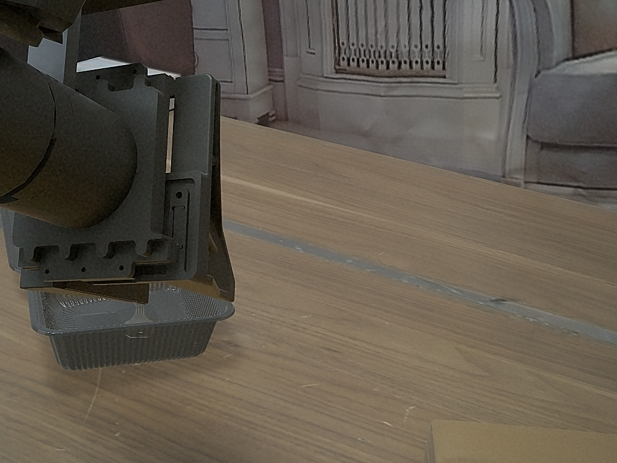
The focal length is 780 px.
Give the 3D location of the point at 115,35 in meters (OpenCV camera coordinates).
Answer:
(-0.273, -0.278, 1.109)

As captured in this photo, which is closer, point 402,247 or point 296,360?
point 296,360

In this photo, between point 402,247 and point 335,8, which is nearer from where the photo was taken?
point 402,247

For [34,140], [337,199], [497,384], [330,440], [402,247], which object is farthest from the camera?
[337,199]

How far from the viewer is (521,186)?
3.011 ft

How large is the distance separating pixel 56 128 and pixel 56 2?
0.157 ft

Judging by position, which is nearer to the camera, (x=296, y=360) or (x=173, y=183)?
(x=173, y=183)

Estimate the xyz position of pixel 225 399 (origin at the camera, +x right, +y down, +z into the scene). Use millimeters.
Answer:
(-58, 117, 546)

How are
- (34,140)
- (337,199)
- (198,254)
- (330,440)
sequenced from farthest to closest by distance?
1. (337,199)
2. (330,440)
3. (198,254)
4. (34,140)

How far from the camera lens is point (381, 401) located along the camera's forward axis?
0.554 meters

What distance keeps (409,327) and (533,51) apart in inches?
15.20

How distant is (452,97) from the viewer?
92.2 cm

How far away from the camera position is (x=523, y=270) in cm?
73.6

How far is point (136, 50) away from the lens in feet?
3.604

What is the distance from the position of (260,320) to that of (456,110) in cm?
42.2

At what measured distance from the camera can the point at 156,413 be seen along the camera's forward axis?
1.734 feet

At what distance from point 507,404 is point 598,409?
66mm

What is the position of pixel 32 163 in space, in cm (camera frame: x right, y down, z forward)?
(-10.3, -2.5, 29.1)

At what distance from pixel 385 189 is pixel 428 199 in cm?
5.0

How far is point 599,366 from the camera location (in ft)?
1.993

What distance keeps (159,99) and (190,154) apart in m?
0.030

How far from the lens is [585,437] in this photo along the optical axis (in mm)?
406

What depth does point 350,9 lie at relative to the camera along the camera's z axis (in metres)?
0.925
